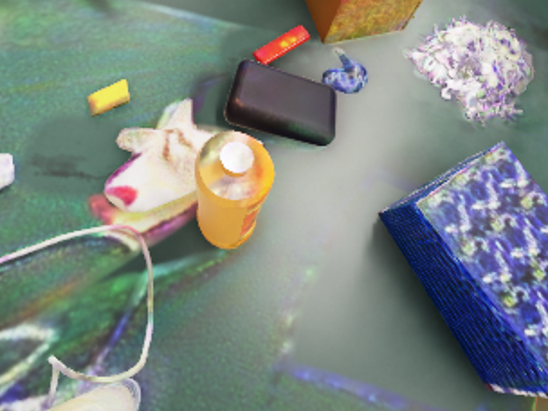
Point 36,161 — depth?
approx. 53.3 centimetres
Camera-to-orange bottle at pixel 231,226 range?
approx. 45.0 centimetres
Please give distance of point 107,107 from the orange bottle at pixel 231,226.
approx. 23.6 centimetres
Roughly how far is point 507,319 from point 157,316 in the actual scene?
approx. 33.4 centimetres
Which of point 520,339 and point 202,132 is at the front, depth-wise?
point 520,339
